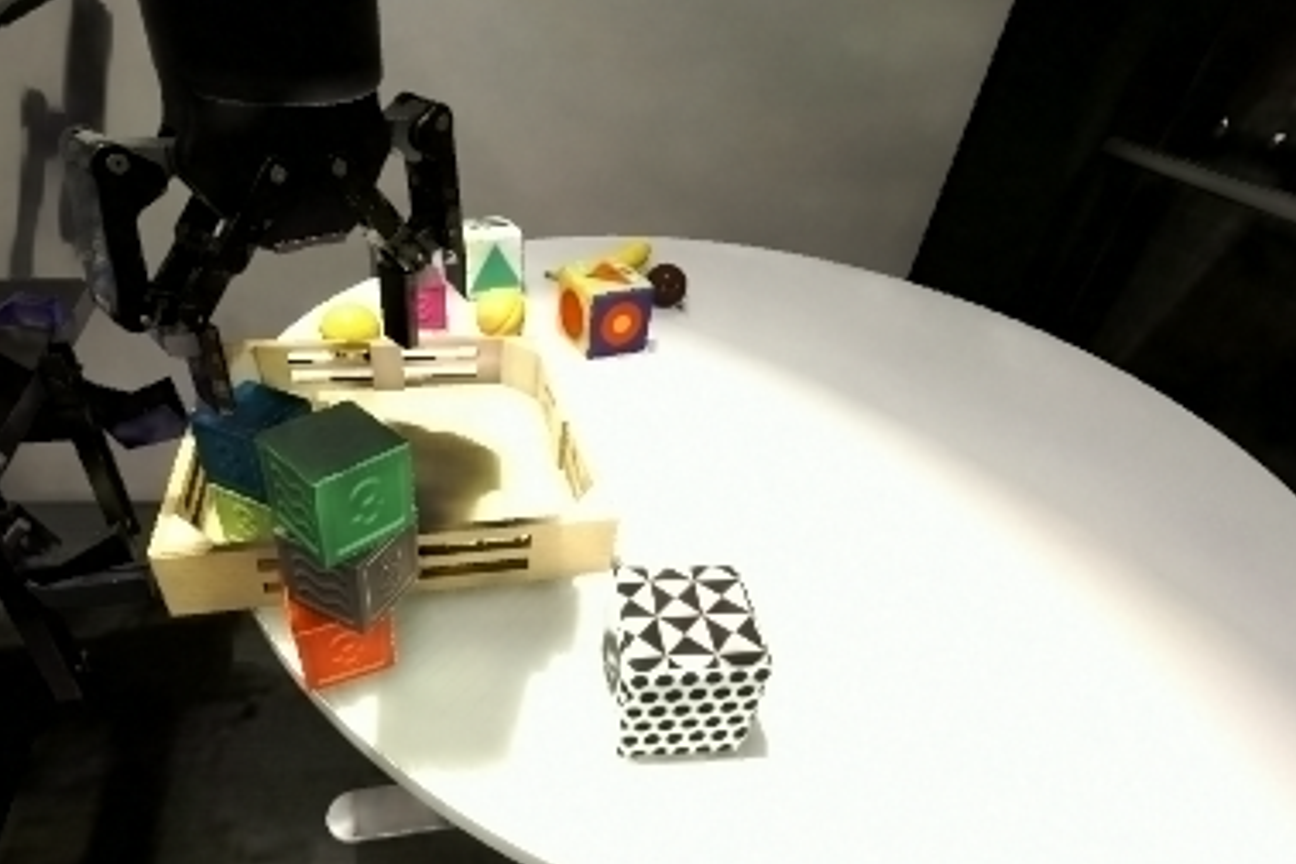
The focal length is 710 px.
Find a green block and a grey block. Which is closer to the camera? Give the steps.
Green block: at (320, 485), depth ≈ 31.7 cm
Grey block: at (306, 581), depth ≈ 38.2 cm
Comparison: 31.7 < 38.2
Closer to the camera: green block
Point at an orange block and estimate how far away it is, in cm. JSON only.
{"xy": [313, 642], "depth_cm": 39.5}
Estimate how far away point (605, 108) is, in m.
1.190
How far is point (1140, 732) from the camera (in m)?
0.441
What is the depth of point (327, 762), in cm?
114.2
